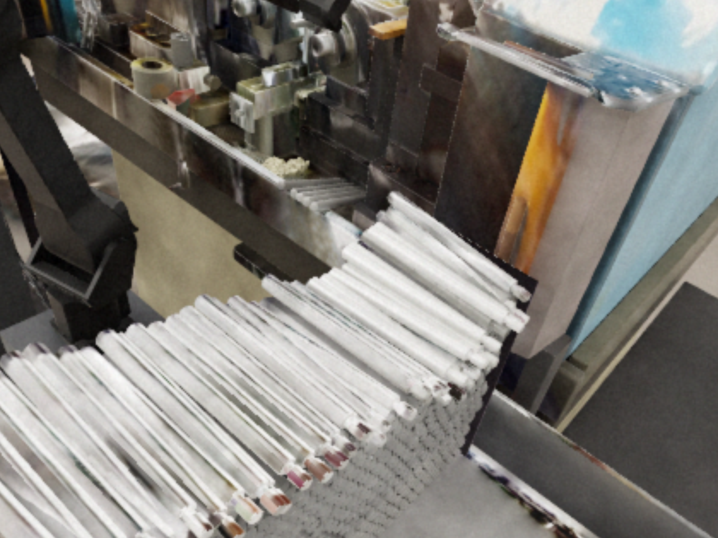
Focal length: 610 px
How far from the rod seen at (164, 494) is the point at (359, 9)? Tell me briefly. My estimate is 77.0 centimeters.
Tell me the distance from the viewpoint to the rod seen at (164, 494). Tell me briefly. That's 32.6 centimeters.
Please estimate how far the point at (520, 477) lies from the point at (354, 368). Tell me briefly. About 33.3 centimeters apart.
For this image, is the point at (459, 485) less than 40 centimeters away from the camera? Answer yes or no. No
